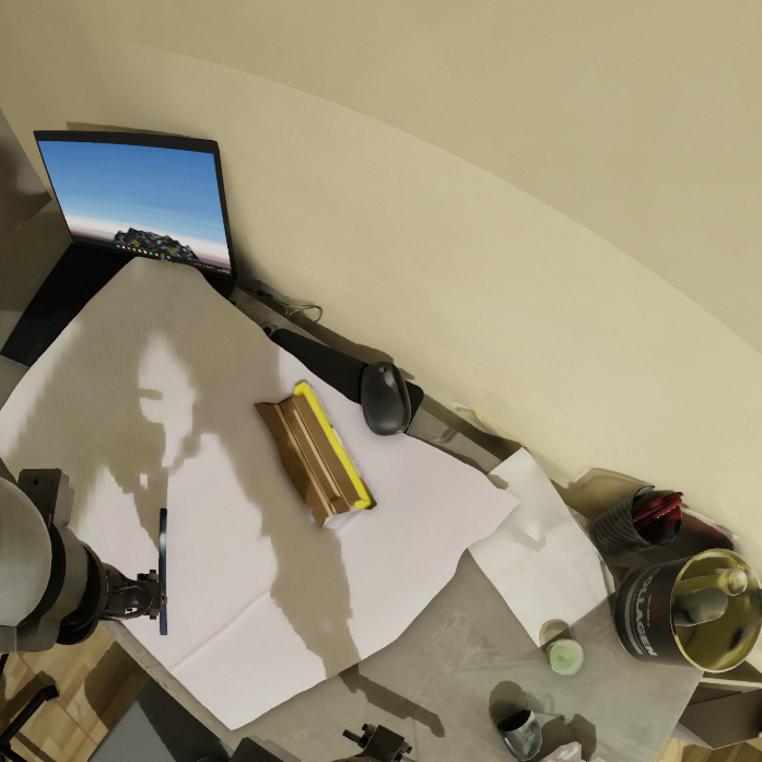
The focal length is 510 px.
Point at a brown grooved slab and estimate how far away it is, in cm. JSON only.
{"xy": [295, 417], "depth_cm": 61.1}
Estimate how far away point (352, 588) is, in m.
0.55
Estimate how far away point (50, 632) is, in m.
0.26
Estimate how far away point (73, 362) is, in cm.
60.2
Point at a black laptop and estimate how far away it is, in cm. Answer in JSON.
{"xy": [101, 196], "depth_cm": 57.8}
